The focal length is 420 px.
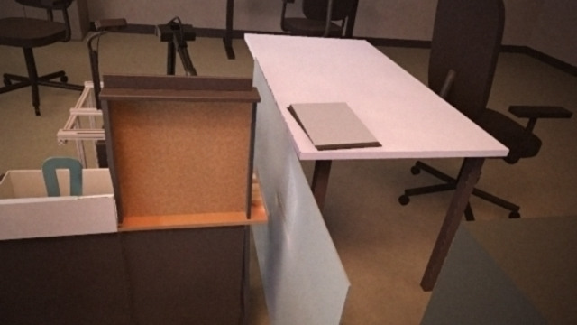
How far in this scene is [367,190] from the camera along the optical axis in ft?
7.699

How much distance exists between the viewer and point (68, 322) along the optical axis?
1224 mm

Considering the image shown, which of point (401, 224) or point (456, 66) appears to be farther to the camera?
point (401, 224)

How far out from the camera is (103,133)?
139.5 centimetres

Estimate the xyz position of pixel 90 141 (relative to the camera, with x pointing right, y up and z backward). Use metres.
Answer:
(-1.177, 0.126, -2.488)

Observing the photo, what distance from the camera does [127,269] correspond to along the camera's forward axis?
116.7 centimetres

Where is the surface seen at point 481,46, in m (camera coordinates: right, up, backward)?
(0.779, 0.467, -1.686)

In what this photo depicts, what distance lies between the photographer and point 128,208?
3.631 ft

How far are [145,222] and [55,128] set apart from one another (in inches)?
72.45

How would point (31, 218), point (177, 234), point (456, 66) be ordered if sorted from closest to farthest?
point (31, 218)
point (177, 234)
point (456, 66)

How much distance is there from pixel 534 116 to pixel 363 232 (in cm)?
88.6

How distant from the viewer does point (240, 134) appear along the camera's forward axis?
3.491 feet

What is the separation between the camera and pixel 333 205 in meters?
2.193

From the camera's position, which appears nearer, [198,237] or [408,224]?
[198,237]

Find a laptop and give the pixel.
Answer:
(346, 125)

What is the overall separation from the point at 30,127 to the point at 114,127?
1955 mm

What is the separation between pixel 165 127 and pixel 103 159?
803 millimetres

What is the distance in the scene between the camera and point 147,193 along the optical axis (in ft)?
3.593
